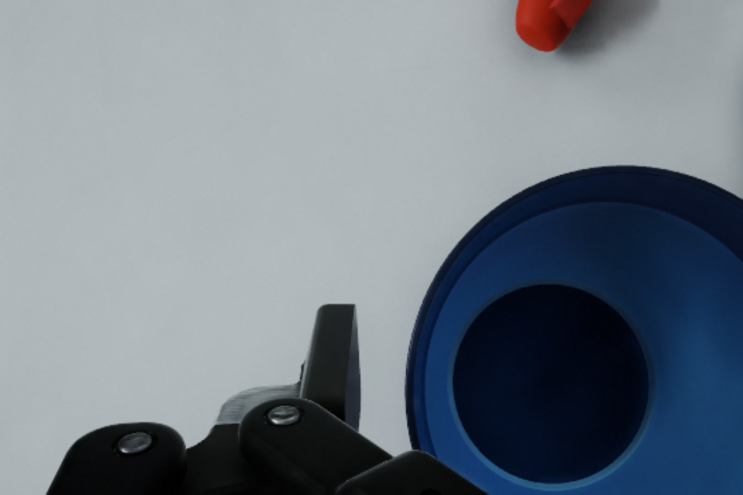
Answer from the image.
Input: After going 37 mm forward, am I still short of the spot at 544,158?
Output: yes
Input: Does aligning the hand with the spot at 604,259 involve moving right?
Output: yes
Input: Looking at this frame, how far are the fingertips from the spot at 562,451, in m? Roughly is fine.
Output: The gap is 0.06 m.
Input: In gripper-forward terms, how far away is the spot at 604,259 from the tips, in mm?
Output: The spot at 604,259 is 26 mm ahead.
